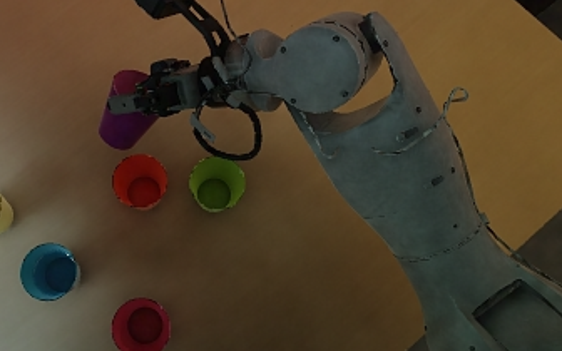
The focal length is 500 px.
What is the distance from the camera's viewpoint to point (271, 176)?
2.524ft

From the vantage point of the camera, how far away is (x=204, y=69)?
510 millimetres

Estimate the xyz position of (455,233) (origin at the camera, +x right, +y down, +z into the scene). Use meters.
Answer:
(0.142, 0.051, 0.481)

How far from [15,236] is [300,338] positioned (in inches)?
17.25

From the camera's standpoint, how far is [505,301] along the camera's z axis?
50.8 centimetres

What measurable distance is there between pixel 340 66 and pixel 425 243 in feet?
0.58

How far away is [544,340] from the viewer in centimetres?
47.9

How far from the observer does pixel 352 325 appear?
739mm

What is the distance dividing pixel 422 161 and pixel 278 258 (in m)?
0.34

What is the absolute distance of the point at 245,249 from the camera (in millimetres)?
734

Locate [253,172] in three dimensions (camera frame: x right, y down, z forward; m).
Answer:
(-0.050, -0.003, 0.765)

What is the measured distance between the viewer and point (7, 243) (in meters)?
0.66

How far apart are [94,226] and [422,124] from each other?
18.65 inches

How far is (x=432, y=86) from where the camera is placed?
857 mm
